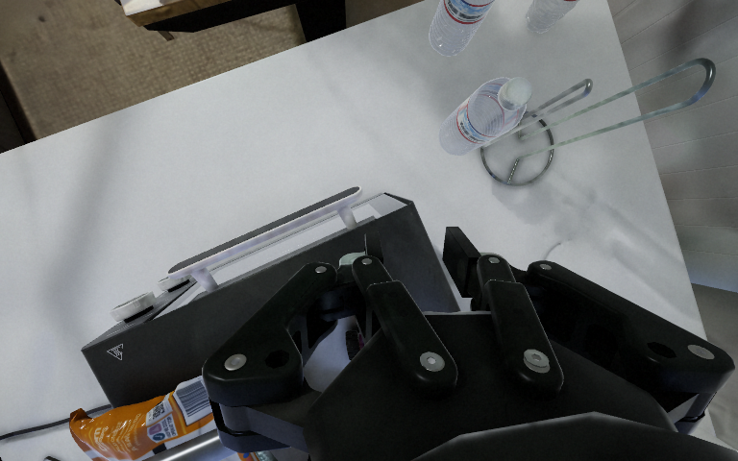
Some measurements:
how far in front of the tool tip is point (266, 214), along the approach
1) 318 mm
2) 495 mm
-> 1
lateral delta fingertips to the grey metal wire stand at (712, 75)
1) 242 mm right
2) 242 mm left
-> 1
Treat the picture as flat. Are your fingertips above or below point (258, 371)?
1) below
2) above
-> 2
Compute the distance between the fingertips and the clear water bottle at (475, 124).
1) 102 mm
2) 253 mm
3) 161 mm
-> 2
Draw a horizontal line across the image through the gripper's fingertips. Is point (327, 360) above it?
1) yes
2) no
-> 2
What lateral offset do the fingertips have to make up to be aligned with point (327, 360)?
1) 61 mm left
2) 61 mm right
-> 1
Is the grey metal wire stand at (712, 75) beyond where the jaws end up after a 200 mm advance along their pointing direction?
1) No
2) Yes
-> 1
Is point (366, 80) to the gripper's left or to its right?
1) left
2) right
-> 1
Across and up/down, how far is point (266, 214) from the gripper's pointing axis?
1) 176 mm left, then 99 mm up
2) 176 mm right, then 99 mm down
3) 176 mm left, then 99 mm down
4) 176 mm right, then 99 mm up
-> 3
